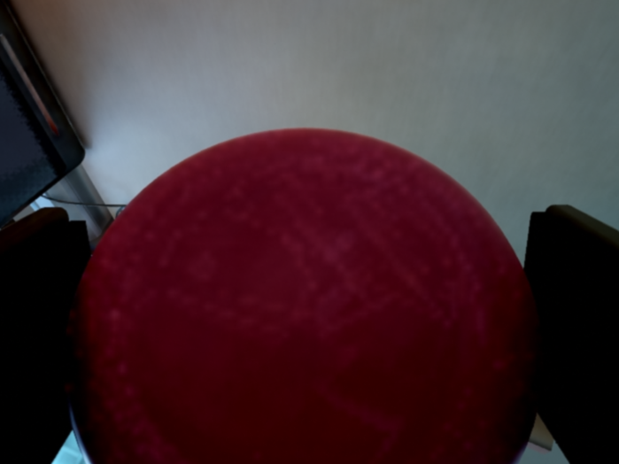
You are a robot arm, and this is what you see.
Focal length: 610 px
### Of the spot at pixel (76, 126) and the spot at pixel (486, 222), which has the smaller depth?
the spot at pixel (486, 222)

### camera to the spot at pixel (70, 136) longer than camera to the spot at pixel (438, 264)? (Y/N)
Y

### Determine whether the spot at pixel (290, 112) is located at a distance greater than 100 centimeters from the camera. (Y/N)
N

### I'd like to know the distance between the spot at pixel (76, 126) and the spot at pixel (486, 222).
75.8 centimeters

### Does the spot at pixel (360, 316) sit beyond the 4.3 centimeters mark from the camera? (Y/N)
Y

